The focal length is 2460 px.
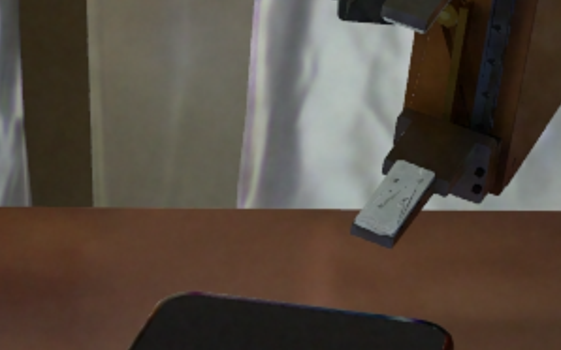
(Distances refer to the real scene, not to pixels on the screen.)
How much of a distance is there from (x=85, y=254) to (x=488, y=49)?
0.322m

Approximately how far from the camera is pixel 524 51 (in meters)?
0.889

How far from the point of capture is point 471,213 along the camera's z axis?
119.2 centimetres

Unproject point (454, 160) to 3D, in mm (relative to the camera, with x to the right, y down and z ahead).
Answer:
(63, -5, 894)

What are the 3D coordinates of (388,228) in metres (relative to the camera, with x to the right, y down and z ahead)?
(0.038, 0.019, 0.858)

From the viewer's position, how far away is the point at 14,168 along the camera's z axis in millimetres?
1939

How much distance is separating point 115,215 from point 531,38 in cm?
35.4

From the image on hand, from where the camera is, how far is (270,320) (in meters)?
0.725

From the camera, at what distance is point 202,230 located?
1175 millimetres

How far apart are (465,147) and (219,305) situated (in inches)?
7.64

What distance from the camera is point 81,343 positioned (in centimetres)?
107.8

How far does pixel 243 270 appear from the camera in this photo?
1.140m

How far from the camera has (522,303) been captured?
1.112 meters

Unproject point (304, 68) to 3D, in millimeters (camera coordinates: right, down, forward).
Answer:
(17, -77, 1771)

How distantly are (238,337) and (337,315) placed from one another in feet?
0.106

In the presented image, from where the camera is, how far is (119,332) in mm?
1087
